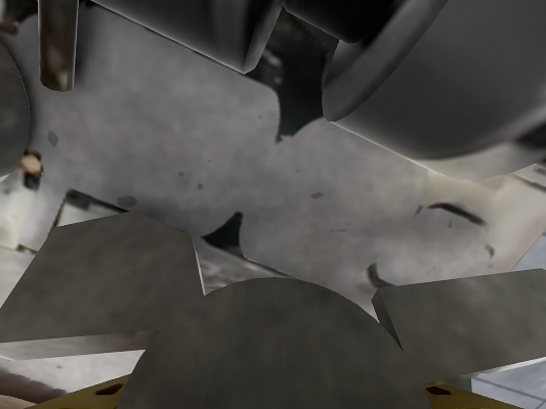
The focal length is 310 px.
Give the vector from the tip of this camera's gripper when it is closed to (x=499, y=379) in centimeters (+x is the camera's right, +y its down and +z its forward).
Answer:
(61.3, 42.0, 75.0)

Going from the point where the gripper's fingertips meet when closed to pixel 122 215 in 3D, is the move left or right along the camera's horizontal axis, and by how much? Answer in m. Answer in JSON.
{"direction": "left", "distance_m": 0.053}

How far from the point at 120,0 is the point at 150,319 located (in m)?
0.074

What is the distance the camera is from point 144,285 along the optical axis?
0.290 feet

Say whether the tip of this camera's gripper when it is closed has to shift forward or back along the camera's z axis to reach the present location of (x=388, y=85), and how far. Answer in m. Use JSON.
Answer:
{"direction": "back", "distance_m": 0.042}

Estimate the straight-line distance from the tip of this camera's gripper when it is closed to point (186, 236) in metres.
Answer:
0.054

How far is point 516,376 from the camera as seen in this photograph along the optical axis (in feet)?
2.759

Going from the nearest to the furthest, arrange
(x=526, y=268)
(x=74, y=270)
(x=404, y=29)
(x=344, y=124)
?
(x=404, y=29) < (x=344, y=124) < (x=74, y=270) < (x=526, y=268)

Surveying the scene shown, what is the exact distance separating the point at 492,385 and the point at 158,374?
3.608 ft

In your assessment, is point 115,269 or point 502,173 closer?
point 502,173

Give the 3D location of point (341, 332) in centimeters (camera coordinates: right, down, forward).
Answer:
(1.8, 3.4, 8.1)

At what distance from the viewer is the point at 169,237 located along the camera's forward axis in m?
0.100

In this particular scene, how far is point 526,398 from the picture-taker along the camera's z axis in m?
0.875

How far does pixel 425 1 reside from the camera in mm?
45

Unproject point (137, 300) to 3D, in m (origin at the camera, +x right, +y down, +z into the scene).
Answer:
(-0.038, 0.027, 0.086)

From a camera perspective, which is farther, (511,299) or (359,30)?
(511,299)

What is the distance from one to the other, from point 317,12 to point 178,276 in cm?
7.7

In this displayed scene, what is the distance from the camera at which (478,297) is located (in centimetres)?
8.9

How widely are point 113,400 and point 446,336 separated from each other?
0.086m

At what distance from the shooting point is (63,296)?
8.6cm

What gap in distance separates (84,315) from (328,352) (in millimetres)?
66

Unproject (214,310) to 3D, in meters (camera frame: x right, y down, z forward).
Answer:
(-0.016, 0.029, 0.084)

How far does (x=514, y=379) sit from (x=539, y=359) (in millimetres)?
1059

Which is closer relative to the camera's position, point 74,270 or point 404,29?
point 404,29

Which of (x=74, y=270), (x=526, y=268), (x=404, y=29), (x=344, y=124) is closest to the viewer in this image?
(x=404, y=29)

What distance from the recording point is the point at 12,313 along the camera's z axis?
0.082 meters

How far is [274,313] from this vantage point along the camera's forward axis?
8.4 centimetres
